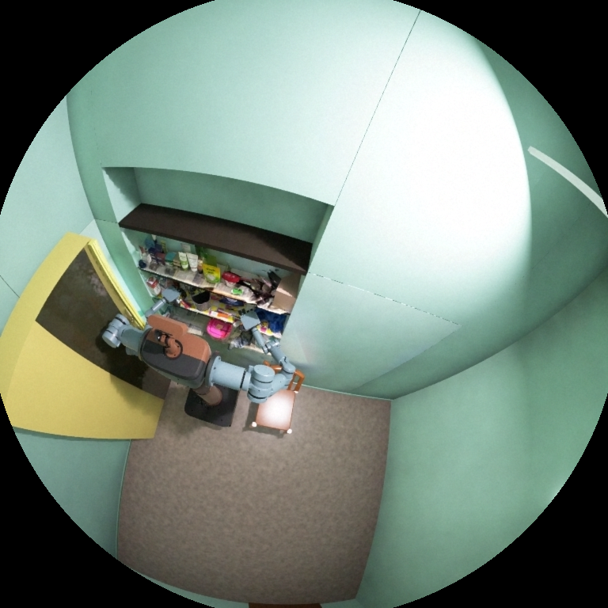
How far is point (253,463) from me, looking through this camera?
1.79 m
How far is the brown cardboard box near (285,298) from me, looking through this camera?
1.13 m
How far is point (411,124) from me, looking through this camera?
0.40 m
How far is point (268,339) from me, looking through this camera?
1.64 m
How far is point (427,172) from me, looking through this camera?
0.50 m
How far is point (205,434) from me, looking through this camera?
1.82 m
